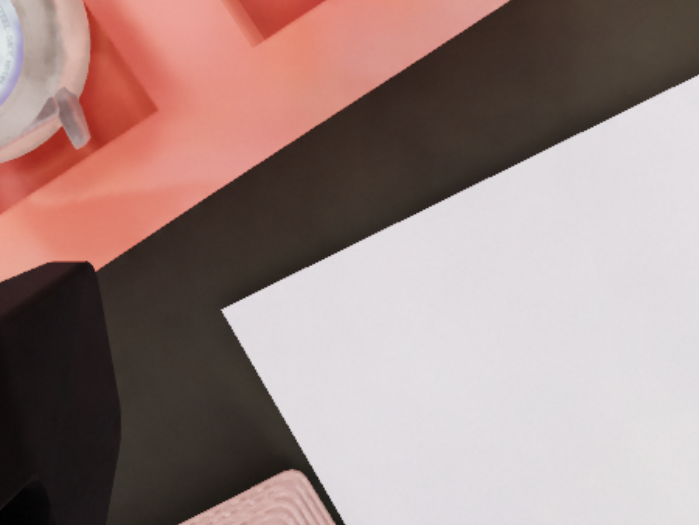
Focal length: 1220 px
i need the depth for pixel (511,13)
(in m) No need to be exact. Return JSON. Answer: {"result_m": 0.27}
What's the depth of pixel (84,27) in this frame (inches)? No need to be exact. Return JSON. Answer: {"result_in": 8}
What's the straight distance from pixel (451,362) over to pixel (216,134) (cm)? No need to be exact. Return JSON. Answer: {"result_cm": 11}
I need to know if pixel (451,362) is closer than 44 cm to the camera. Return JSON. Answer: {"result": true}
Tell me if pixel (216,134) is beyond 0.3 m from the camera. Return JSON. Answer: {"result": false}
